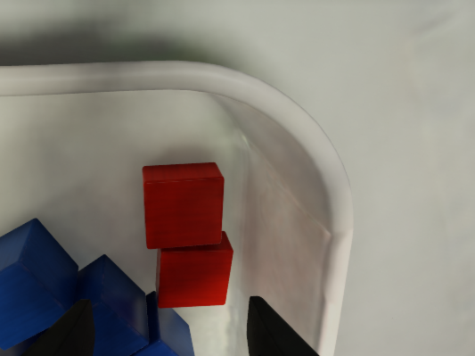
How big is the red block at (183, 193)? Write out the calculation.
True size ≈ 3.4 cm
Edges: (182, 164), (186, 246)
Size in the image = √((186 - 182)² + (246 - 164)²) = 82 px
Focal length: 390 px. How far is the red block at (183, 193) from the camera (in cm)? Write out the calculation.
Distance = focal length · true size / size in the image = 390 · 3.4 / 82 = 16.2 cm
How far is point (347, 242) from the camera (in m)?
0.115
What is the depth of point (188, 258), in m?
0.166
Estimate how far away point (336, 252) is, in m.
0.116
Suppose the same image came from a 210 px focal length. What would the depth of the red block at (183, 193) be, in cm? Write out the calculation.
Distance = focal length · true size / size in the image = 210 · 3.4 / 82 = 8.7 cm
